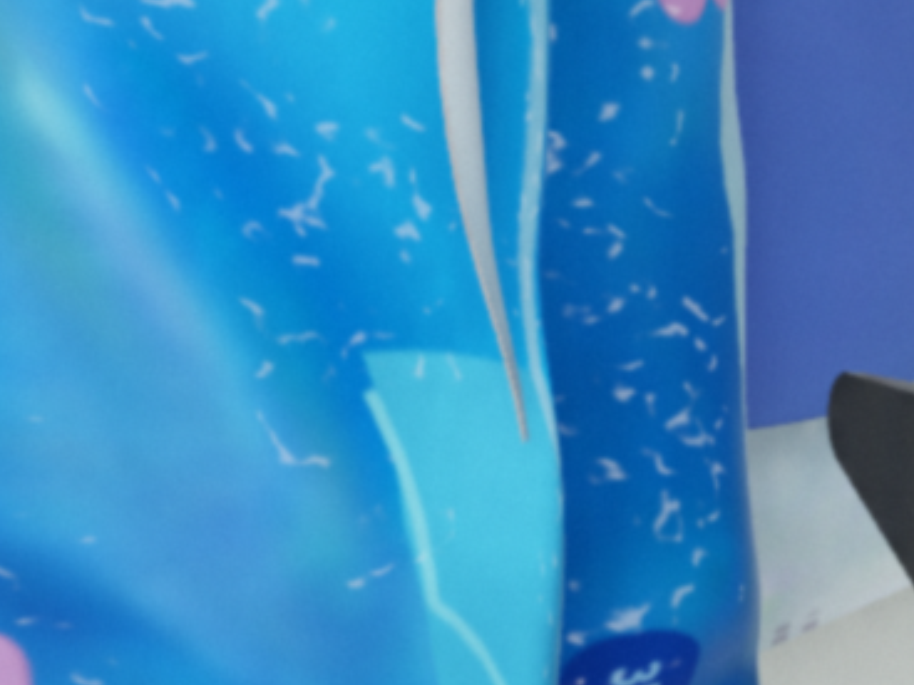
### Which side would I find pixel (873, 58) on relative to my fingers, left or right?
Right.

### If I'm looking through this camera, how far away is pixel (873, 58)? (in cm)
19.7 centimetres.

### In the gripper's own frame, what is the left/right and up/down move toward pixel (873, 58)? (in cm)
8.3 centimetres right; 2.3 centimetres up.

